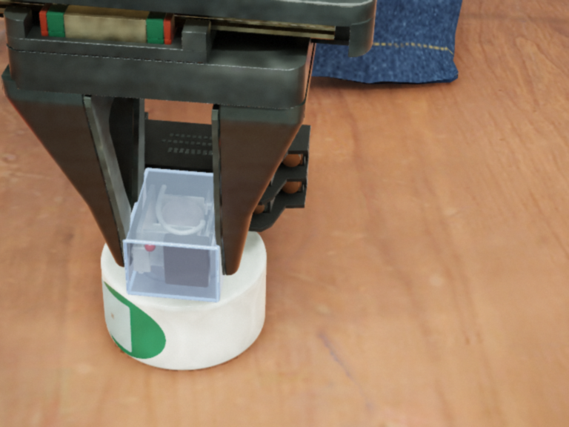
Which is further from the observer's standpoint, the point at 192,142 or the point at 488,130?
the point at 488,130

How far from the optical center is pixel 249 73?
26.6 centimetres

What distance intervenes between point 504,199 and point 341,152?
0.07 meters

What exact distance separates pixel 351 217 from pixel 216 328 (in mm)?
95

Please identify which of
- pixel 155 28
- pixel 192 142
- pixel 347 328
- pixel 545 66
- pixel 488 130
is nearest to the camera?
pixel 155 28

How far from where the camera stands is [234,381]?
36.9 cm

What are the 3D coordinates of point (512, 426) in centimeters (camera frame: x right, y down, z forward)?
(7.0, 6.6, 35.7)

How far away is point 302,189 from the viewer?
1.235ft

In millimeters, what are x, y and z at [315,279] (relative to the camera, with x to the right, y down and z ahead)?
(11, 23, 410)

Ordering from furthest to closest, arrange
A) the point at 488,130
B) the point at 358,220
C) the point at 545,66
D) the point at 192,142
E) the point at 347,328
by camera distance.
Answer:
the point at 545,66 > the point at 488,130 > the point at 358,220 > the point at 347,328 > the point at 192,142

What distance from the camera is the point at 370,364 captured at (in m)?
0.38

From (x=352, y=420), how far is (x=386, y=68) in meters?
0.20

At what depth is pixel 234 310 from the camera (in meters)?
0.36

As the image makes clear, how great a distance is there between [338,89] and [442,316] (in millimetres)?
150

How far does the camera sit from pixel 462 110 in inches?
19.71

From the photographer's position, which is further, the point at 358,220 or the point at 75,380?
the point at 358,220

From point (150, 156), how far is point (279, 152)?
80 mm

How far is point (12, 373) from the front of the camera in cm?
36.9

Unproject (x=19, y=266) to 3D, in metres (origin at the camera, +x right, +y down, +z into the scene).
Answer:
(-0.094, 0.019, 0.410)

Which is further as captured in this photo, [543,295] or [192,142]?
[543,295]

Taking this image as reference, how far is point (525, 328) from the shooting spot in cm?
39.2

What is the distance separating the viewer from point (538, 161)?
47.2 cm

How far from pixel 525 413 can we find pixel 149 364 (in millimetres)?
120
